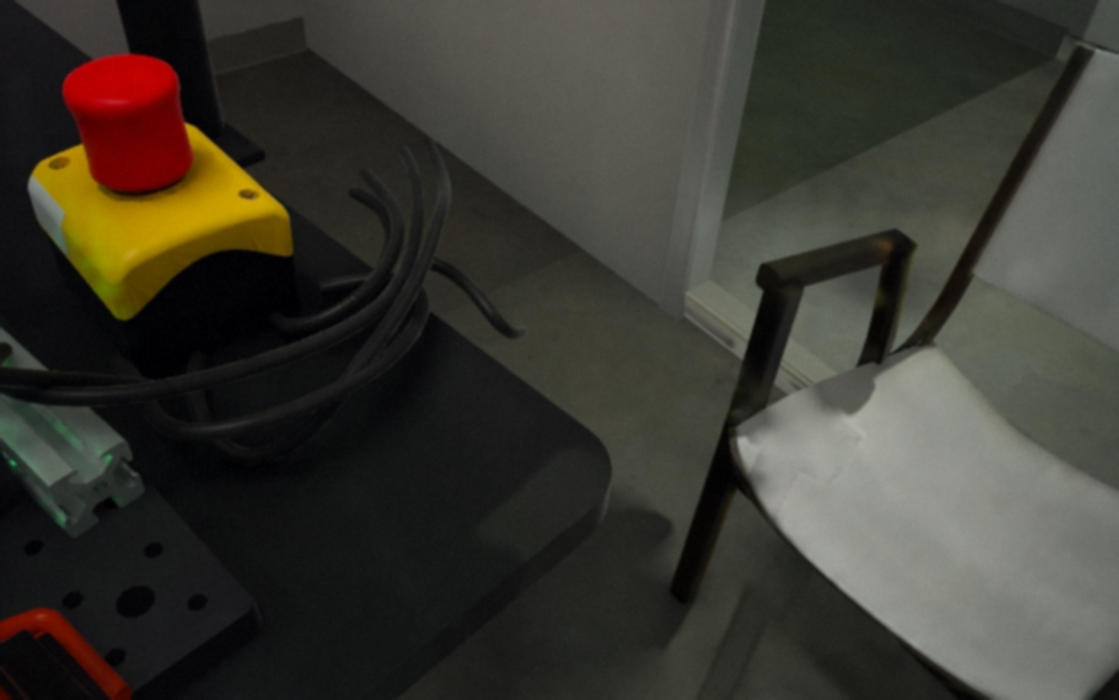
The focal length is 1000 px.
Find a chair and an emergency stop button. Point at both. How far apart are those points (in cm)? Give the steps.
Chair: at (1013, 605), depth ~ 96.1 cm
Emergency stop button: at (147, 124), depth ~ 34.3 cm
Gap in the image plane ~ 66.4 cm
Depth gap = 96.1 - 34.3 = 61.8 cm
Total distance = sqrt(gap in the image plane**2 + depth gap**2) = sqrt(66.4**2 + 61.8**2) = 90.7 cm
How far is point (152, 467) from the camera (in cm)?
34.6
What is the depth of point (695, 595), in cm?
141.8
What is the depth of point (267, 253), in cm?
37.7
